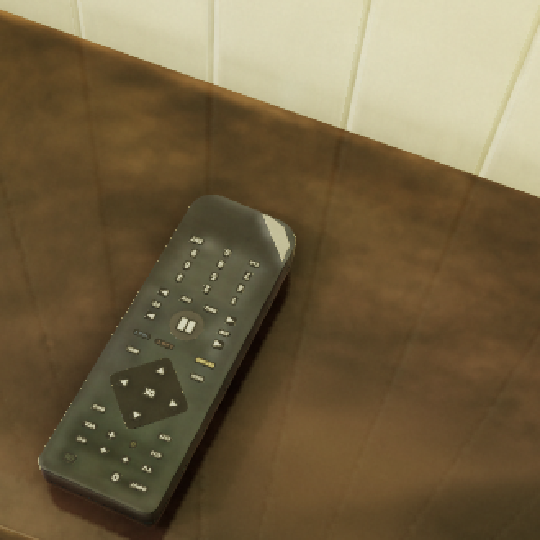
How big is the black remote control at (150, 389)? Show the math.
True size ~ 16.0 cm
Edge pixels: (91, 503), (245, 206)
Size in pixels = sqrt((245 - 91)**2 + (503 - 206)**2) = 335 px
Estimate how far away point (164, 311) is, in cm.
47.7
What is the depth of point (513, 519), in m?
0.48
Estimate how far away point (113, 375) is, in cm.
45.8
